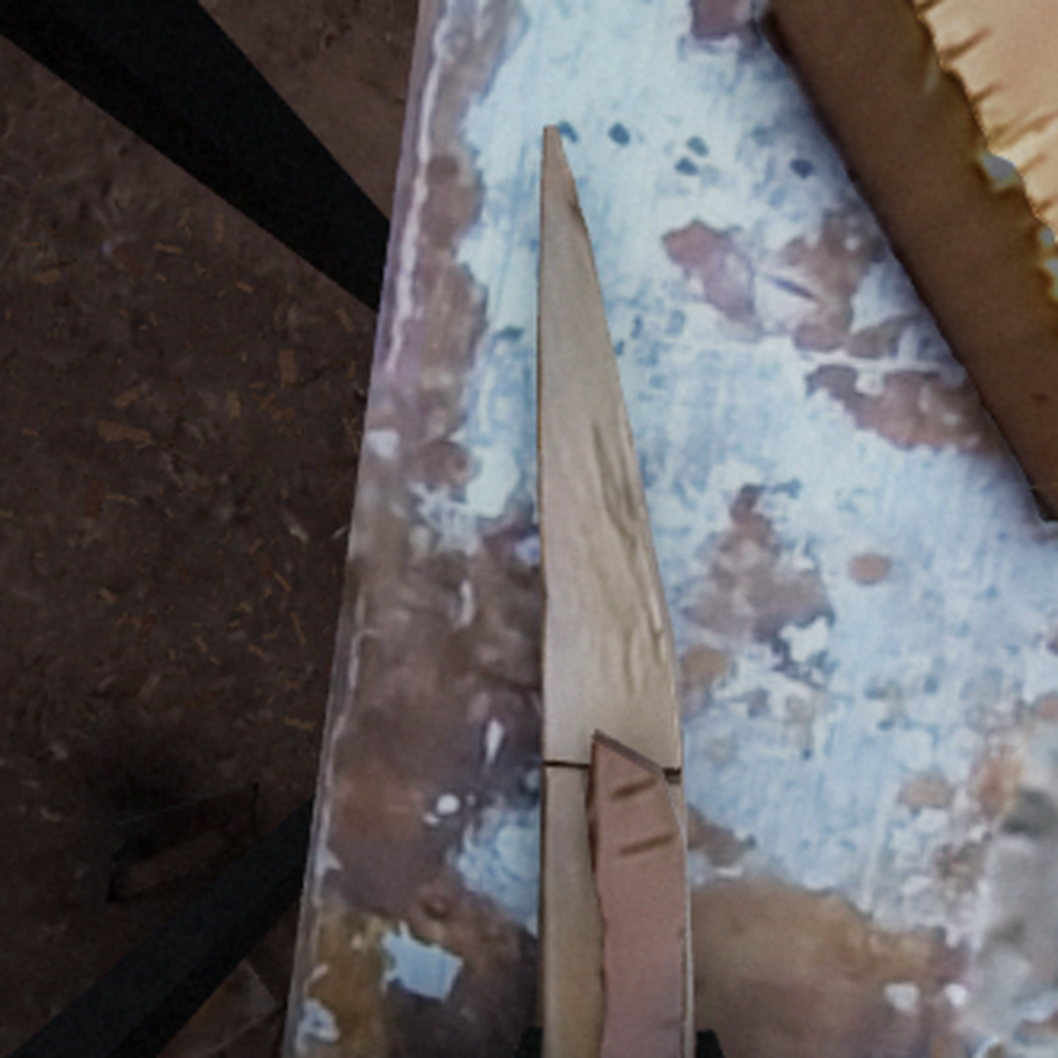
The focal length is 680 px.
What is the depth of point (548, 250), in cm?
11.0
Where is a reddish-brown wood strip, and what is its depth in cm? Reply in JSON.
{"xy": [640, 925], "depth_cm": 10.3}
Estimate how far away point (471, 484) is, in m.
0.134
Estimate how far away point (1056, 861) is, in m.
0.132
